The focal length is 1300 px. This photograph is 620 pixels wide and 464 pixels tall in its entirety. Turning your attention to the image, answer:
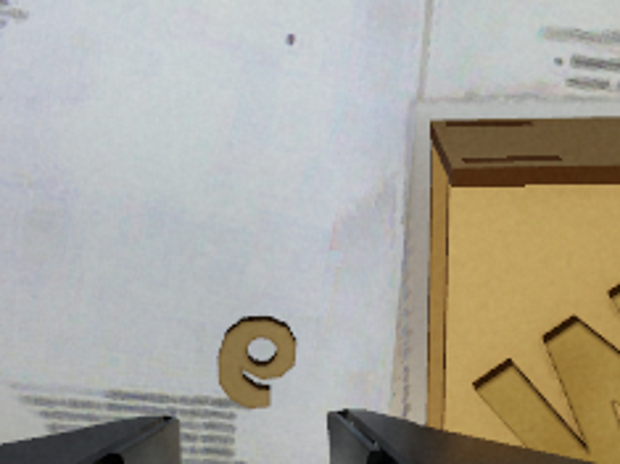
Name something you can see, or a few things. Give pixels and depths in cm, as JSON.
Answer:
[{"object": "small wooden digit", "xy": [230, 375], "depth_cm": 22.8}]

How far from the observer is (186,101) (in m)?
0.22

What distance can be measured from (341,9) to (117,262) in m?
0.06

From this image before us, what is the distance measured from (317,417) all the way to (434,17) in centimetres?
7.4

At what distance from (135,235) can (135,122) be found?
0.02 m

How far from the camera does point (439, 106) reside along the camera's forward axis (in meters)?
0.22

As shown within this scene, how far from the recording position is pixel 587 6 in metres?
0.21

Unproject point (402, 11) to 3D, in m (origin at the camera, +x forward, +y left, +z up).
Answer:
(0.215, -0.015, 0.036)

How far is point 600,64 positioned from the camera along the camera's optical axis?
0.22 metres

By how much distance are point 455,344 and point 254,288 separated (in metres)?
0.04

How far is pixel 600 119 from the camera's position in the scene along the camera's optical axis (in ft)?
0.71

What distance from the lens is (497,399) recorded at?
7.92 inches

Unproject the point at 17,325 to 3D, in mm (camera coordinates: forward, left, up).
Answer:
(228, 52, -16)

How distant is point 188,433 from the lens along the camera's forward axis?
9.22 inches

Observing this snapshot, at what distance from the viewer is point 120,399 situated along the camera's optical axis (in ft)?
0.76
